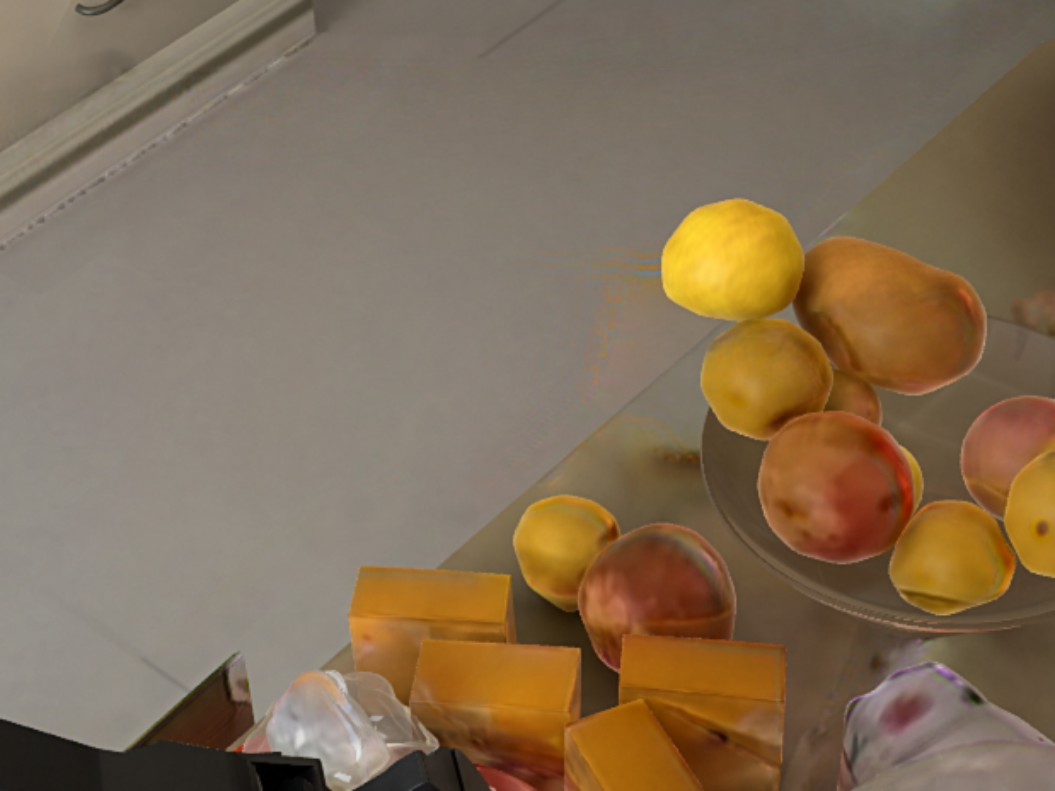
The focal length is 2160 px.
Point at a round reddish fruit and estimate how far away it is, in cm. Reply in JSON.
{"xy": [835, 491], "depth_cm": 123.5}
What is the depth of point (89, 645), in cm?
200.6
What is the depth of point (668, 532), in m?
1.278
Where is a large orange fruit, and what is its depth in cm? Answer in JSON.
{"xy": [917, 309], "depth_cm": 131.8}
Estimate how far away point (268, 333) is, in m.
2.310
